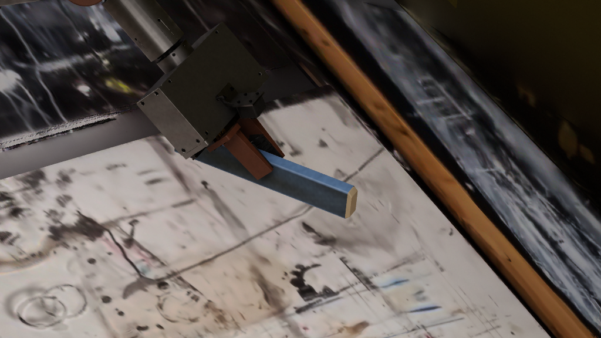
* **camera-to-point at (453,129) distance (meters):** 2.7
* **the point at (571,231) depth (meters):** 2.5
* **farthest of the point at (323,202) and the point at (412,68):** point at (412,68)
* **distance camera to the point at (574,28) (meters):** 2.5
